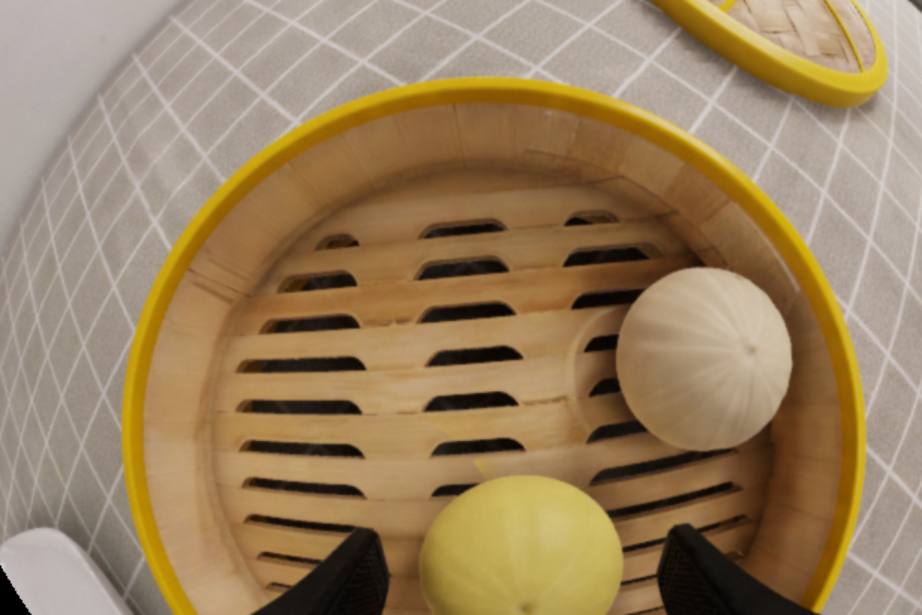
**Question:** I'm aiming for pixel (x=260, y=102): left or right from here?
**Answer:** left

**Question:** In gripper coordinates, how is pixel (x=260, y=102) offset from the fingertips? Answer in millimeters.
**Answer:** 143 left, 156 up, 114 forward

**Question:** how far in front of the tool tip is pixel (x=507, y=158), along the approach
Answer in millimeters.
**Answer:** 60

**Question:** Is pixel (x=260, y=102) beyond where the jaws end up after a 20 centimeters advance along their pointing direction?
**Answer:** nope

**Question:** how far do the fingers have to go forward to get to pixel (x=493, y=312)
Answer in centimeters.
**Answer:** 7.1

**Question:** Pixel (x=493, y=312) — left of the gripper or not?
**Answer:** yep

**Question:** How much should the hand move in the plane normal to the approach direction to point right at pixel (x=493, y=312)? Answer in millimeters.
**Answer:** 10 left, 51 up

